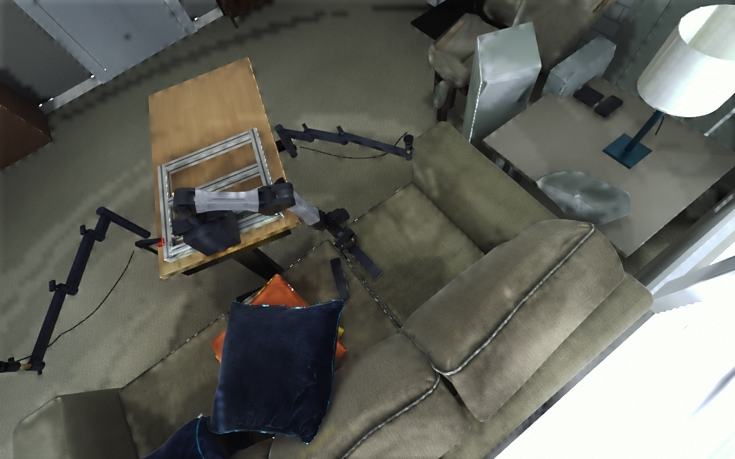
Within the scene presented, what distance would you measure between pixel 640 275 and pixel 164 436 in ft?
7.54

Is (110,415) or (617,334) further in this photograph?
(110,415)

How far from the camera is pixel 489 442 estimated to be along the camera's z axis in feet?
2.87

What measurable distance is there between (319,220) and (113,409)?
115.1 centimetres

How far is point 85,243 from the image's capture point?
110.3cm

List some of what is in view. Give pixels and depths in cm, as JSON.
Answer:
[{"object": "black square slab", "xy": [591, 95], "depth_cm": 137.2}, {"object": "navy pillow", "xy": [283, 349], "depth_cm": 99.9}, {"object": "black rounded slab", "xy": [610, 107], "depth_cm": 131.3}, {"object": "sofa cushion", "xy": [527, 271], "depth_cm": 92.8}, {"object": "black remote", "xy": [339, 282], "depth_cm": 142.5}]

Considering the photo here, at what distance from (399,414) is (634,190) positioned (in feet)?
3.81

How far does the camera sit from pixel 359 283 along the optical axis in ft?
4.71

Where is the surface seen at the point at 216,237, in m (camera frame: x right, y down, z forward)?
(-0.548, 0.030, 1.155)

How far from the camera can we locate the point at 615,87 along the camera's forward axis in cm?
139.3

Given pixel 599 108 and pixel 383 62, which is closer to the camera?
pixel 599 108

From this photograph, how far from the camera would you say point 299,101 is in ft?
8.69

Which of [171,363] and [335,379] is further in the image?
[171,363]

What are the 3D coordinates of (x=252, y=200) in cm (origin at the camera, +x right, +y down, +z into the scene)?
(-39.5, -10.0, 109.2)

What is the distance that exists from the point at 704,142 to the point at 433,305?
122.5 cm

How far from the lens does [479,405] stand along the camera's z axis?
32.06 inches

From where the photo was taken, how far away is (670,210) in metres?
1.13

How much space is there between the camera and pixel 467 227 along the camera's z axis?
4.537ft
